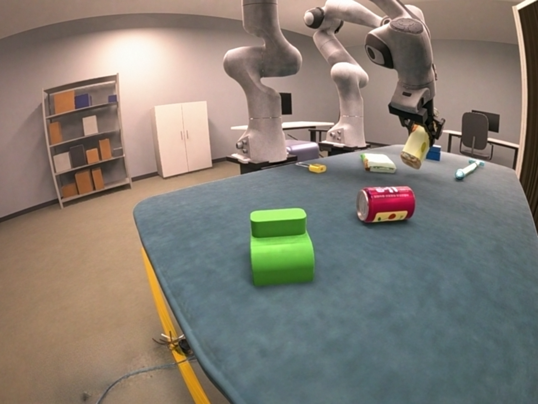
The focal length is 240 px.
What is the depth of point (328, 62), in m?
0.984
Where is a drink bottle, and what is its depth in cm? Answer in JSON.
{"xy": [417, 144], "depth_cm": 53.5}
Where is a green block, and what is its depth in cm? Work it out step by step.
Position in the image: (276, 243)
Edges: (279, 209), (284, 283)
Size in pixels = √((284 - 279)² + (283 - 209)²) = 74 px
Real size ≈ 8.1 cm
Depth = focal length · real size / size in pixels = 240 · 8.1 / 74 = 26.3 cm
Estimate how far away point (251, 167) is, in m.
0.747
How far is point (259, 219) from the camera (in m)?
0.249
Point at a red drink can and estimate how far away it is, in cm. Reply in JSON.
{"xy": [397, 205], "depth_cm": 32.2}
